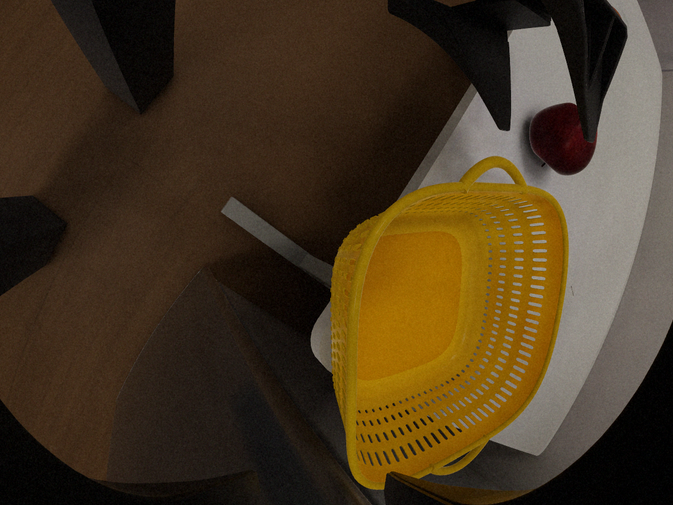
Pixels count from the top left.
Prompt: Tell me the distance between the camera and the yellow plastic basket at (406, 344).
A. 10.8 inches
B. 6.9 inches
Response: A

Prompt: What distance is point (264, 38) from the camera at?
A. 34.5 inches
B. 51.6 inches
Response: A

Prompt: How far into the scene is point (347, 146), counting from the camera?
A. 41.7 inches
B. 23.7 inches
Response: A

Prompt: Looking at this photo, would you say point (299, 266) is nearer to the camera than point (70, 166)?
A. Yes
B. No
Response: B

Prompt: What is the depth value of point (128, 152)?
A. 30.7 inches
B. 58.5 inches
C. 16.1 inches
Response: A

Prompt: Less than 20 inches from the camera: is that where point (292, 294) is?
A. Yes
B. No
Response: B

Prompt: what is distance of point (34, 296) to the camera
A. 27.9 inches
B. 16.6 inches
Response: A

